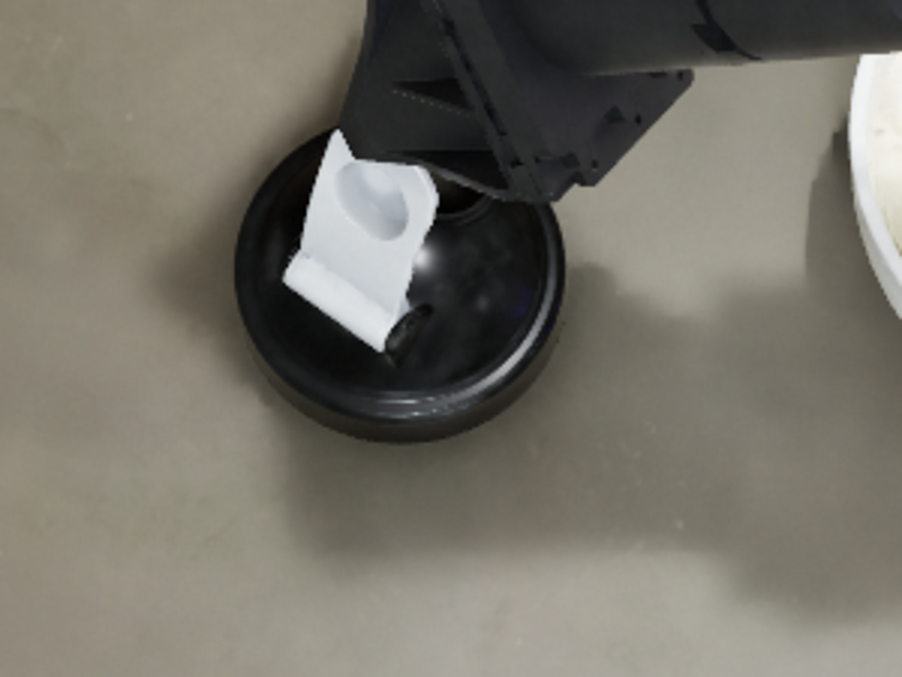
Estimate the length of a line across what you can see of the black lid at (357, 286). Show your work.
True span ≈ 9.5 cm
Endpoints: (237, 243), (550, 355)
Span in the image = √((550 − 237)² + (355 − 243)²) = 332 px
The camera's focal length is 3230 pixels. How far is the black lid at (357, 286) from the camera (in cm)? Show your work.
Depth = focal length × true span ÷ span in the image = 3230 × 9.5 ÷ 332 = 92.4 cm
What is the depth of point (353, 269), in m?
0.89
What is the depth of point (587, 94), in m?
0.77
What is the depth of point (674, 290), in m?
0.94
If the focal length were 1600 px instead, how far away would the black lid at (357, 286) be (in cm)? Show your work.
Depth = focal length × true span ÷ span in the image = 1600 × 9.5 ÷ 332 = 45.8 cm
